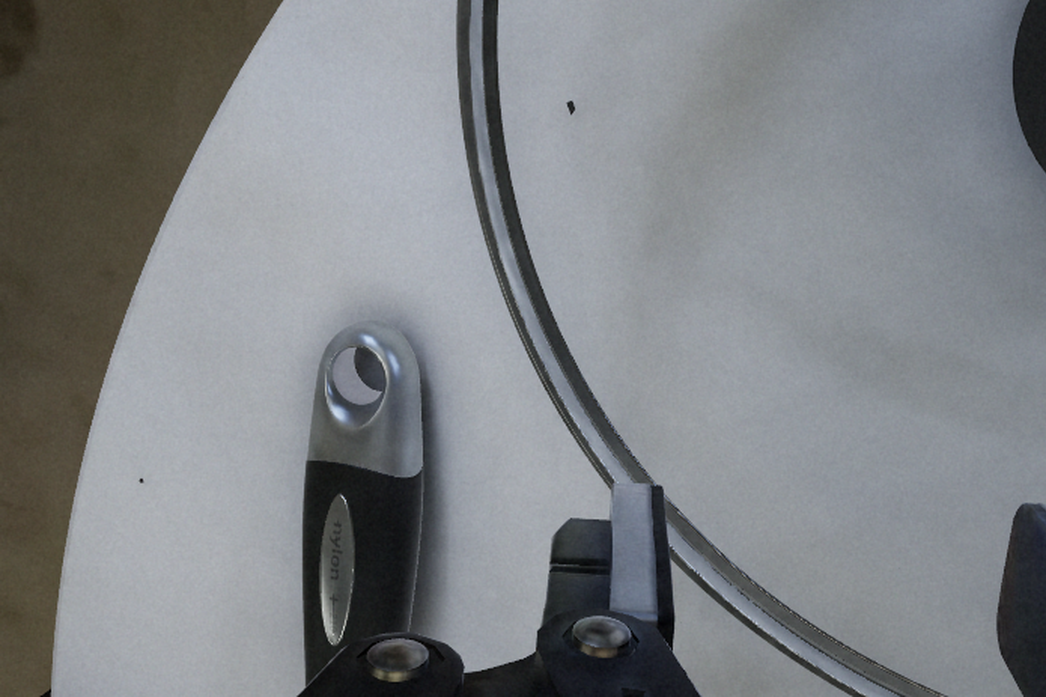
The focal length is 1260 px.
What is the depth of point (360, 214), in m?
0.304
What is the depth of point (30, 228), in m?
1.283
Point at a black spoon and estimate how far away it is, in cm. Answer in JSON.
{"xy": [377, 511], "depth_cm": 30.0}
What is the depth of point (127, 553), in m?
0.362
